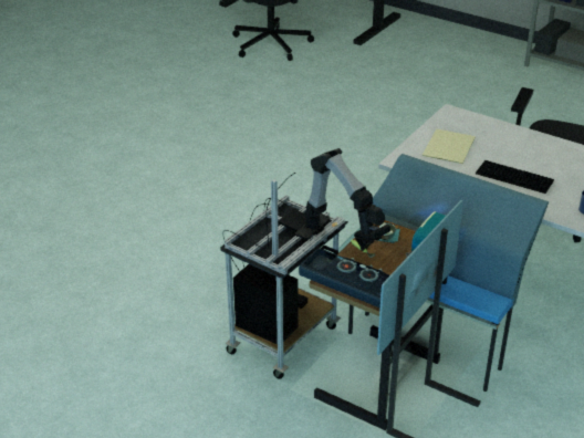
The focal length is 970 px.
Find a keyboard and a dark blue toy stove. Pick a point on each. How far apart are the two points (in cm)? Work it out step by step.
Keyboard: pixel (490, 173), depth: about 475.7 cm
Dark blue toy stove: pixel (368, 283), depth: about 405.5 cm
Gap across the image: about 81.3 cm
Depth gap = 475.7 - 405.5 = 70.2 cm
Distance = sqrt(gap across the image^2 + depth gap^2) = sqrt(81.3^2 + 70.2^2) = 107.4 cm
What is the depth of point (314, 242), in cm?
434.7
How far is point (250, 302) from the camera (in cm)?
451.8
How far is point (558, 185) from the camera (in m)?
4.721
